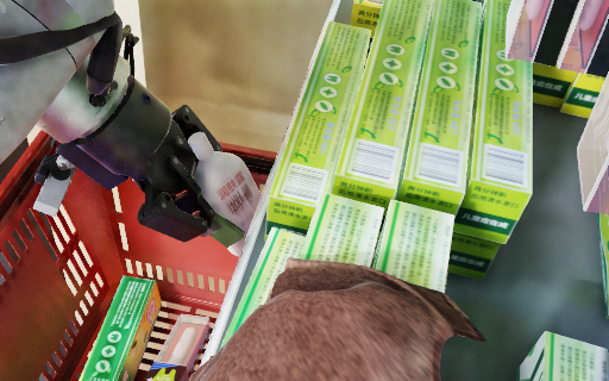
Input: Looking at this photo, would you say the green box at pixel <115, 345> is nearer to the camera than point <400, 0>? Reply YES or NO.
Output: NO
Input: What's the distance to point <469, 58> from the camera position in centimetres? Just the number.
Output: 43.2
Input: Please tell me the depth of point <570, 256> as seen from the camera. Give it in centimetres. Just the number.
Output: 44.9
Input: Camera-wise, point <215, 301> or point <559, 51>, which is closer?
Output: point <559, 51>
Input: the camera and point <504, 355> less than 30 centimeters apart? Reply YES or NO.
Output: NO
Input: Looking at this photo, what's the depth of point <394, 201> in centimetres? Just the number.
Output: 34.4
Input: Can you measure point <400, 0> to the green box at pixel <115, 345> in centimetres? Just the number.
Output: 52.7
Input: How far off is point <215, 301> from point <469, 58> in centimetres? Just the number.
Output: 55.5
